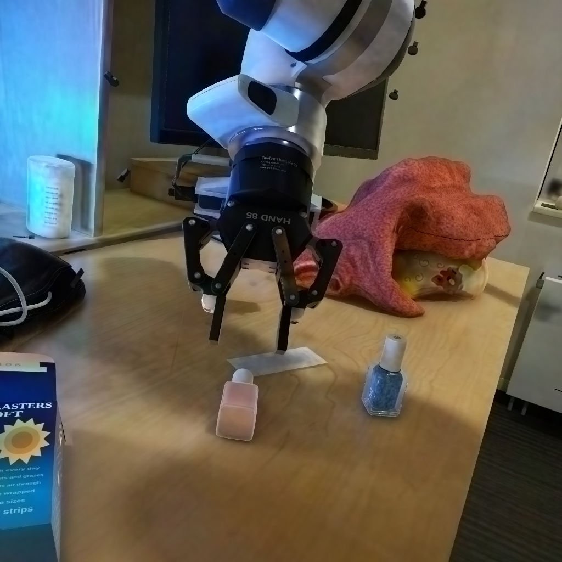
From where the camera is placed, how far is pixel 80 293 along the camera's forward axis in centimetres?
55.8

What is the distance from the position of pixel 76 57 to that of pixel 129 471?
577 millimetres

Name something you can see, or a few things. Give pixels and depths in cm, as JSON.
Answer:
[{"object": "white jar", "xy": [45, 208], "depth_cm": 70.2}, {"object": "flat strip", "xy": [294, 357], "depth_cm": 51.9}, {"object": "pink nail polish", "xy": [234, 417], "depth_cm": 37.9}, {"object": "red cloth", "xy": [367, 225], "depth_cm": 67.8}, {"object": "blue nail polish", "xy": [385, 397], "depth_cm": 44.2}]

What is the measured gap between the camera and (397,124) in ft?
6.75

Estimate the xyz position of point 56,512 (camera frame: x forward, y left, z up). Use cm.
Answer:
(27.5, 11.7, -12.0)

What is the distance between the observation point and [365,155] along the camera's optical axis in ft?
3.38

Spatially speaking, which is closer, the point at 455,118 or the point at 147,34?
the point at 147,34

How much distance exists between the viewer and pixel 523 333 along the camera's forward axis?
2.01 metres

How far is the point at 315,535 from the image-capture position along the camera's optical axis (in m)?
0.31

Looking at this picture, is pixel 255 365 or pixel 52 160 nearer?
pixel 255 365

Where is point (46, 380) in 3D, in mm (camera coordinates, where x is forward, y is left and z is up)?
(353, 157, -67)

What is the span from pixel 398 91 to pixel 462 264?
1465mm

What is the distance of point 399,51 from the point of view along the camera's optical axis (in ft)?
1.43

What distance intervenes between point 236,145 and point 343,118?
1.720 feet

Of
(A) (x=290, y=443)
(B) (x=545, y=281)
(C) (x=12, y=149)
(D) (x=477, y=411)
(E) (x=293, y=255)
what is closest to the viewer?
(A) (x=290, y=443)

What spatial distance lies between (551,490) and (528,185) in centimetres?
102.4

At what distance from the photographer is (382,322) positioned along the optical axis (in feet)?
2.14

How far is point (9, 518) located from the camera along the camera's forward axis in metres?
0.25
